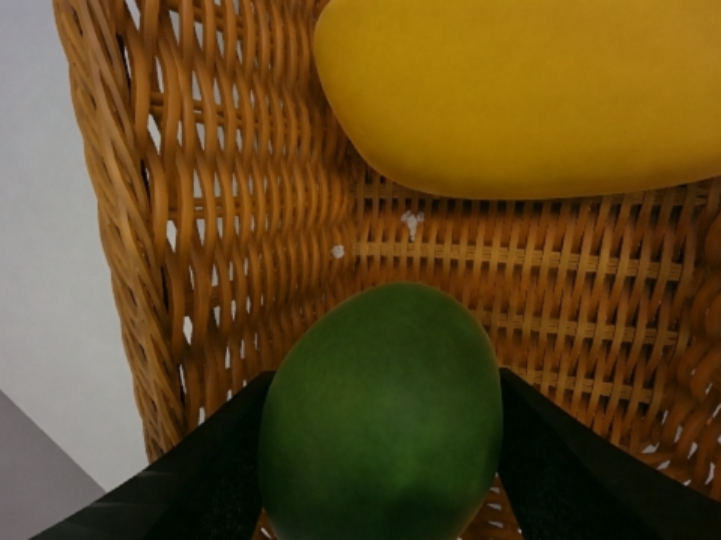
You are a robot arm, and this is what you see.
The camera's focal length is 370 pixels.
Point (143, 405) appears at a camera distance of 10.0 centimetres.
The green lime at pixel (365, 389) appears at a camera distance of 7.6 centimetres.
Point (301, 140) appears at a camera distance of 12.5 centimetres.
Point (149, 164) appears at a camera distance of 9.1 centimetres.
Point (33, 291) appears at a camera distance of 26.7 centimetres.
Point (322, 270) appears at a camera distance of 14.1 centimetres.
